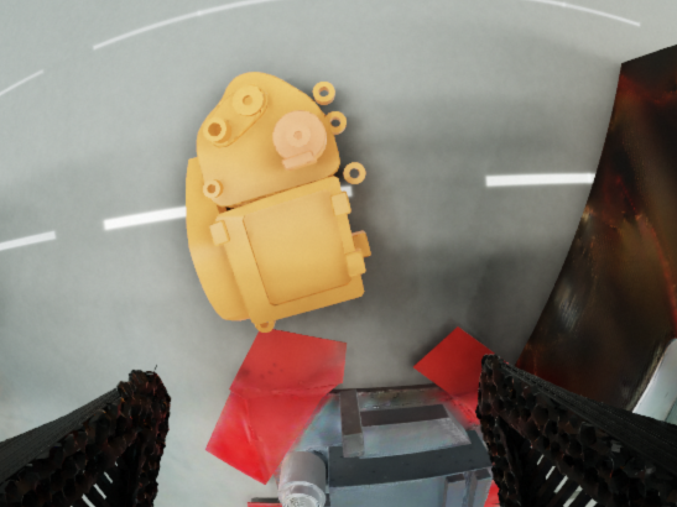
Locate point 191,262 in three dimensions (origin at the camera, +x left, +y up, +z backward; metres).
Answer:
(0.069, -0.004, -0.162)

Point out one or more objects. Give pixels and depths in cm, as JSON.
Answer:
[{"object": "grey jig", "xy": [404, 477], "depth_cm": 14.9}]

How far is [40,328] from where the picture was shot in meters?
0.169

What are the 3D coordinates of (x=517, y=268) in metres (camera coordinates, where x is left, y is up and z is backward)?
(-0.088, -0.007, -0.163)

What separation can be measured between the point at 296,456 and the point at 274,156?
0.152m

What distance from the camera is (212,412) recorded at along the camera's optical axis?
17.9cm

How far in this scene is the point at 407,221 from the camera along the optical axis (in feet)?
0.520

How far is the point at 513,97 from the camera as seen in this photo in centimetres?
14.7

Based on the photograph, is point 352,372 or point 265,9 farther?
point 352,372

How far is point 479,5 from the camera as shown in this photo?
0.137m

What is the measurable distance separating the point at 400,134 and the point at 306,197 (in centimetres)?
5.4

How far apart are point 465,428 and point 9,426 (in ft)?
1.138

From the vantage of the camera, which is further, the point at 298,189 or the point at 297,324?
the point at 297,324

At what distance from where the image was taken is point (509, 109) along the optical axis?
0.148 metres

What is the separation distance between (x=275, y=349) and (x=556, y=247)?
14.9 cm

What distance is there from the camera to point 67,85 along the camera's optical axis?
141mm

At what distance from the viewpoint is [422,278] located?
164 mm
